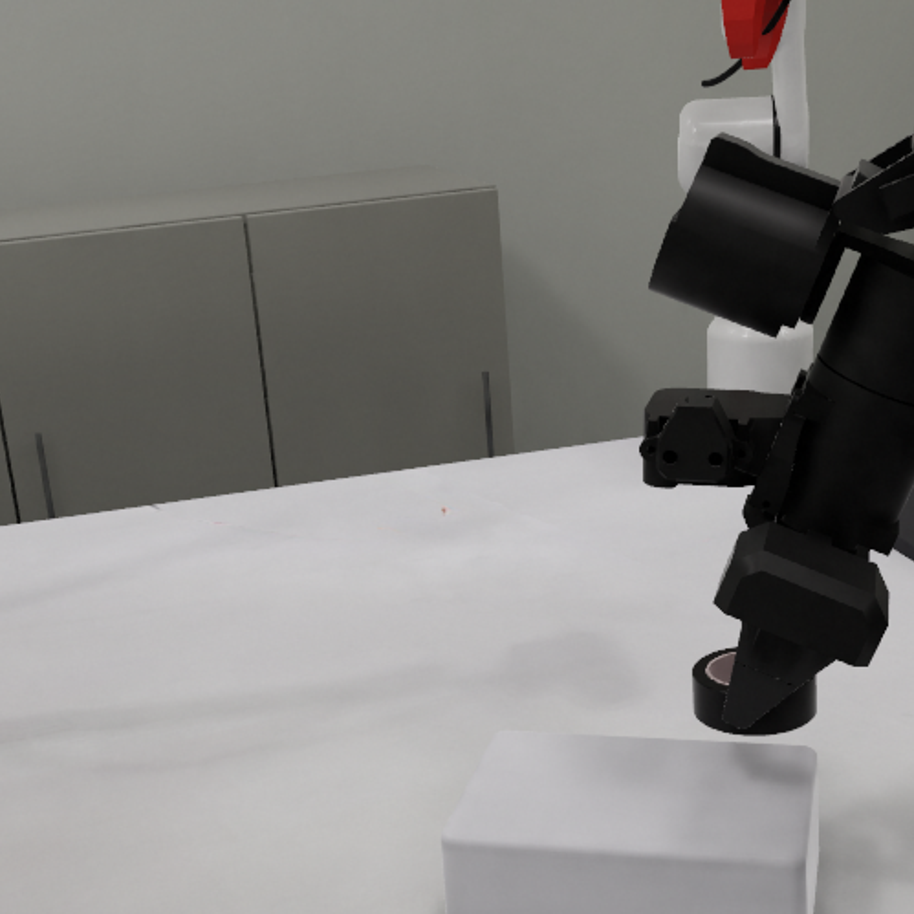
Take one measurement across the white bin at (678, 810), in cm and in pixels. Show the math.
Real size ≈ 15.6 cm
Edges: (441, 842), (818, 861)
Apparent size = √((818 - 441)² + (861 - 842)²) = 377 px
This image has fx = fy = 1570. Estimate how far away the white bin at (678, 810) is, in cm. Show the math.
Distance = focal length · real size / apparent size = 1570 · 15.6 / 377 = 65.0 cm
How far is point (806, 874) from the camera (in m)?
0.635
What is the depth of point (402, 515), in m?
1.267
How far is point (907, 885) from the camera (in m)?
0.703
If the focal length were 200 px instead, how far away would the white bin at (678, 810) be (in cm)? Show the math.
Distance = focal length · real size / apparent size = 200 · 15.6 / 377 = 8.3 cm
